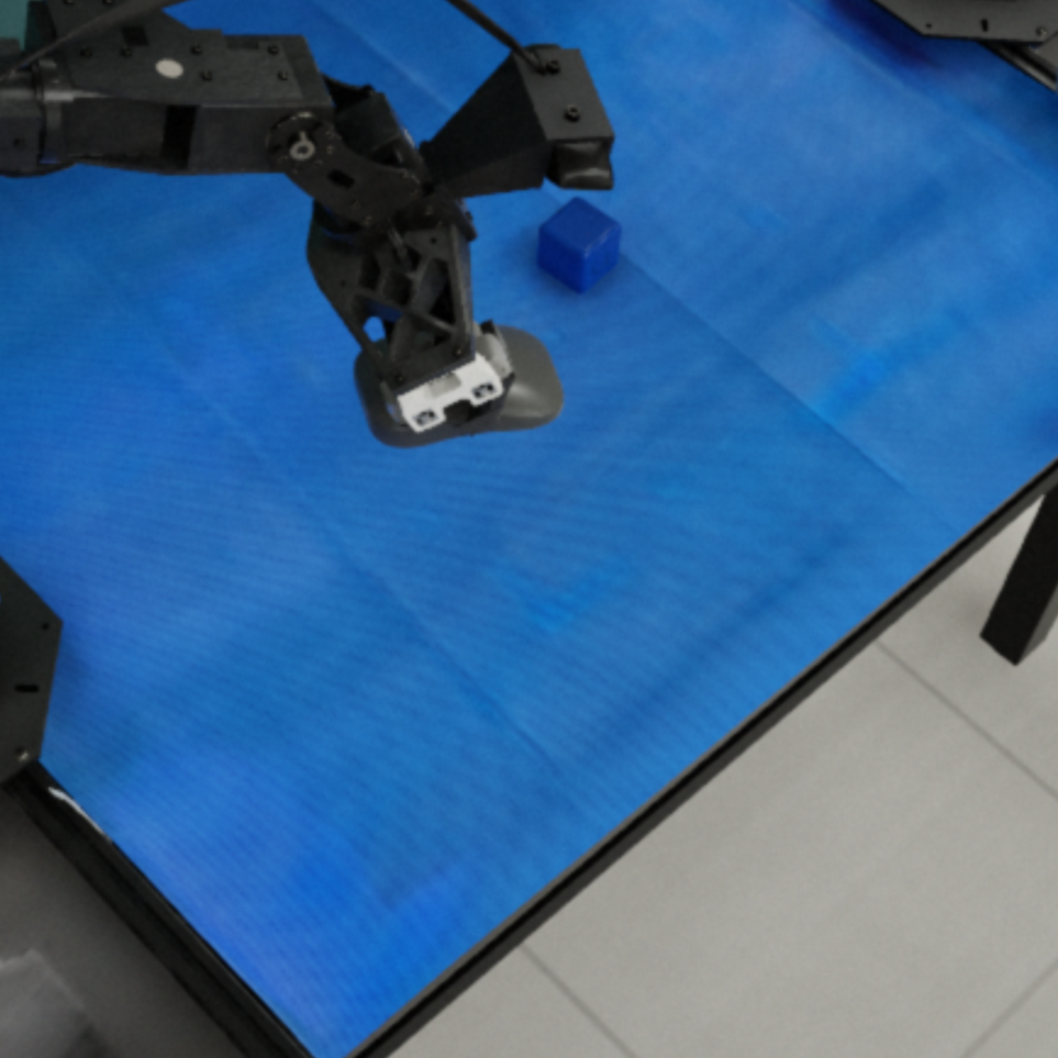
Can I get the width of the blue block (m)? Tell me briefly.
Around 0.06 meters across.
Need depth of the blue block from the camera. Answer in m. Tell me briefly.
Looks like 1.28 meters.
